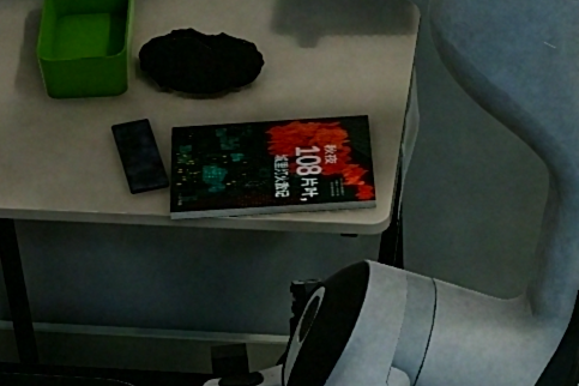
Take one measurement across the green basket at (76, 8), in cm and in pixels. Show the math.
True size ≈ 10.5 cm
Opposite edges: (39, 35), (132, 35)
Apparent size = 132 − 39 = 93 px
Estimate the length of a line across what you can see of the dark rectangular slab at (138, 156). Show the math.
True size ≈ 4.2 cm
Opposite edges: (121, 162), (158, 150)
Apparent size = √((158 − 121)² + (162 − 150)²) = 39 px
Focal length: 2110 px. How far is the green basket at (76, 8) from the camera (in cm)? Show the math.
Distance from the camera = focal length × true size / apparent size = 2110 × 10.5 / 93 = 238.2 cm
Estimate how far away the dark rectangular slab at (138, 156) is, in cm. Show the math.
Distance from the camera = focal length × true size / apparent size = 2110 × 4.2 / 39 = 227.2 cm
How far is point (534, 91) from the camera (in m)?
1.237
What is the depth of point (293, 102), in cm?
230.5
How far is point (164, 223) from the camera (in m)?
2.188
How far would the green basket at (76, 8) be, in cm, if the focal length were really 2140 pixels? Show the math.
Distance from the camera = focal length × true size / apparent size = 2140 × 10.5 / 93 = 241.6 cm
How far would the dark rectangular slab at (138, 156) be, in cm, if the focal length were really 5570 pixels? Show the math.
Distance from the camera = focal length × true size / apparent size = 5570 × 4.2 / 39 = 599.8 cm
